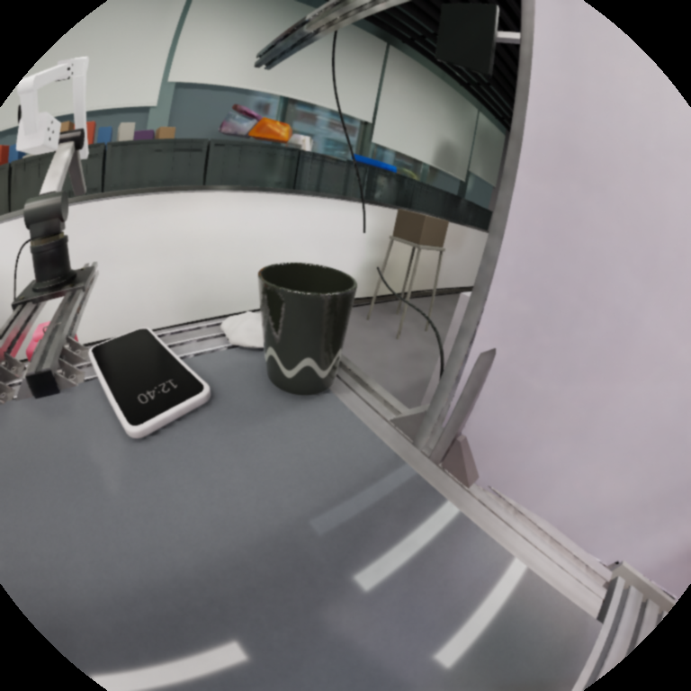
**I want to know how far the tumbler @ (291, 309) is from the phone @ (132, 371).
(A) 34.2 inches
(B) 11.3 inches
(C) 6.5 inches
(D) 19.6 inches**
(C)

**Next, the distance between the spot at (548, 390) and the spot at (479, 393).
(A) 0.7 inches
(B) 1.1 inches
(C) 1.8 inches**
(C)

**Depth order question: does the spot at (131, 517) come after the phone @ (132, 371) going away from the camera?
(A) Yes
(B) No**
(B)

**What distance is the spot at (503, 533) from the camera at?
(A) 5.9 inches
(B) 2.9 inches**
(A)

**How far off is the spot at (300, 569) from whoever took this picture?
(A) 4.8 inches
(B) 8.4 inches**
(A)

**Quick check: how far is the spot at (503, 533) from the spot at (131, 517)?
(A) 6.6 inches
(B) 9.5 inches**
(B)

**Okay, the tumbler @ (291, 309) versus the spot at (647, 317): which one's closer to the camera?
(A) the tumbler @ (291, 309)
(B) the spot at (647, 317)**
(B)

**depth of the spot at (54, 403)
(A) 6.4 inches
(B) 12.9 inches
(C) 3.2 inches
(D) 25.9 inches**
(A)

